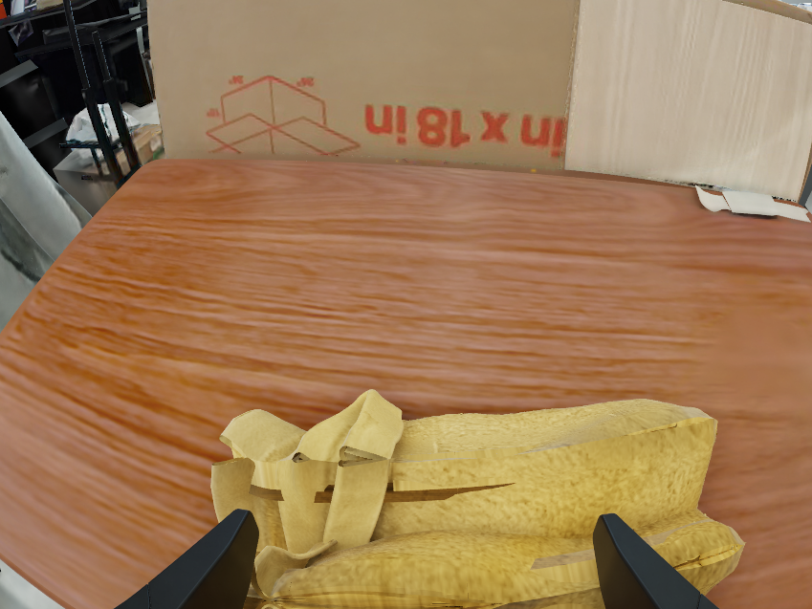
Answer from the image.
left or right of the gripper, the white tape located at (x=740, y=201)? Answer in a sentence.
The white tape located at (x=740, y=201) lies to the gripper's right.
sideways and vertical correction to aim the gripper at the brown cardboard sheet located at (x=287, y=59)? Answer in a sentence.
You point straight at the brown cardboard sheet located at (x=287, y=59) after moving 11.9 cm left and 13.7 cm up.
What's the remaining forward stroke to the white tape located at (x=740, y=201)? Answer in a sentence.
The forward offset of the white tape located at (x=740, y=201) from the gripper's fingertips along the approach axis is 23.0 cm.
Determine the left-right offset of the light wood grain board located at (x=735, y=73) from the fingertips. Answer in a sentence.
The arm's lateral step to align the jaws with the light wood grain board located at (x=735, y=73) is 22.9 cm right.
Which is closest to the pincers, the spot at pixel (x=247, y=278) or the spot at pixel (x=153, y=521)? Answer in a sentence.
Of the spot at pixel (x=247, y=278) and the spot at pixel (x=153, y=521), the one closer to the gripper's fingertips is the spot at pixel (x=153, y=521).
What's the image-vertical offset of the light wood grain board located at (x=735, y=73) from the gripper's line in the wrist camera? Answer in a sentence.
To bring the jaws onto the light wood grain board located at (x=735, y=73) vertically in the wrist view, the gripper should travel 13.5 cm up.
If the end effector travels 20 cm straight along where it's pointed, does it stop short of the brown cardboard sheet located at (x=287, y=59)? True or false?
true
